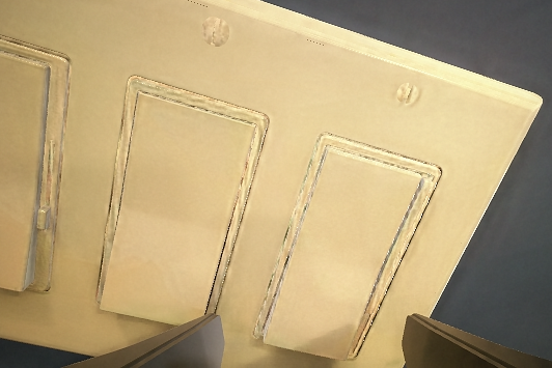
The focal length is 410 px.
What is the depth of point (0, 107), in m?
0.095
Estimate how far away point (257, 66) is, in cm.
9.5
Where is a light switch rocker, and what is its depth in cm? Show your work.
Location: (205, 146)
Edge pixels: (121, 200), (228, 227)
Size in pixels = √((228 - 121)² + (227 - 200)²) = 110 px
Actual size ≈ 2.8 cm
Depth = focal length × actual size / size in pixels = 410 × 2.8 / 110 = 10.4 cm
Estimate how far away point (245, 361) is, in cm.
12.9
